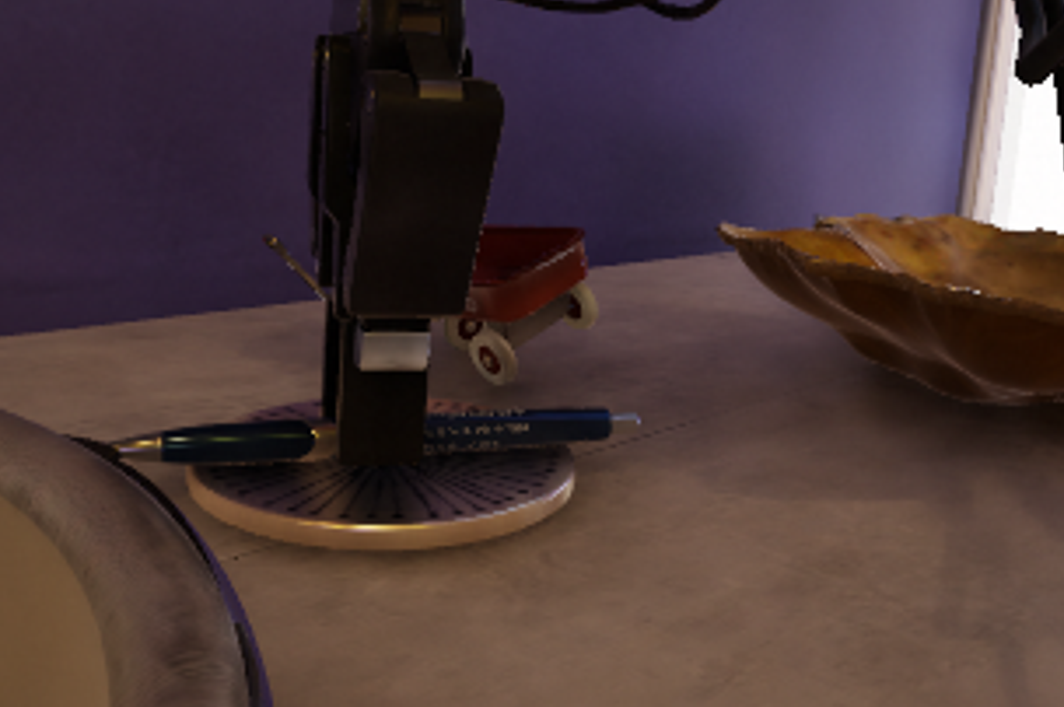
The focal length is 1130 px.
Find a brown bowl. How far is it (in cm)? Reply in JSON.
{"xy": [1002, 334], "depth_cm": 36.0}
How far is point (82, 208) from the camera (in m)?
0.462
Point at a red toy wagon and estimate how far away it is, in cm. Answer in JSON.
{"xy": [512, 306], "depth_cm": 39.2}
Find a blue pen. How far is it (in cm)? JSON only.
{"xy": [197, 442], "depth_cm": 28.5}
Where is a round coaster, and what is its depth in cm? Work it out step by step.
Pixel: (414, 505)
Opposite edges: (210, 513), (570, 492)
Apparent size = sqrt((570 - 210)^2 + (513 - 492)^2) = 361 px
Physical size: about 8.9 cm
Depth = focal length * physical size / apparent size = 1130 * 8.9 / 361 = 27.9 cm
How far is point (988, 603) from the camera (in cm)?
26.4
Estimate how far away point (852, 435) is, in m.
0.384
